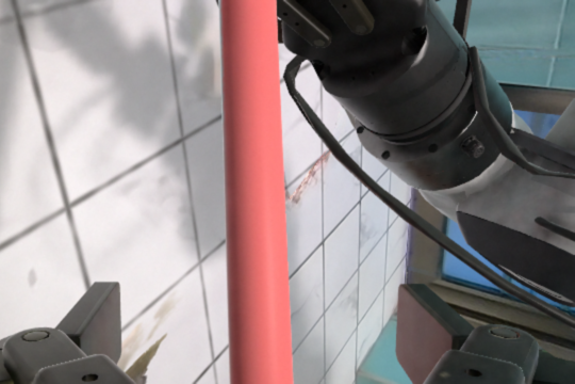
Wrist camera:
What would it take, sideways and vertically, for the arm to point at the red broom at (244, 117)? Left by 0.3 centimetres / up by 5.3 centimetres.
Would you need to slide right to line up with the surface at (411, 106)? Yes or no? Yes.
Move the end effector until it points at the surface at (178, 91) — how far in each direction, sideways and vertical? Left by 6.0 centimetres / up by 7.4 centimetres.
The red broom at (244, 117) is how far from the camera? 21.9 centimetres.
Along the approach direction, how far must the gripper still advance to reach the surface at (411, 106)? 15.6 centimetres.
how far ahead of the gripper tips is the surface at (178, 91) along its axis 38.8 centimetres.
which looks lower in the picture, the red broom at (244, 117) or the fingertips The fingertips.
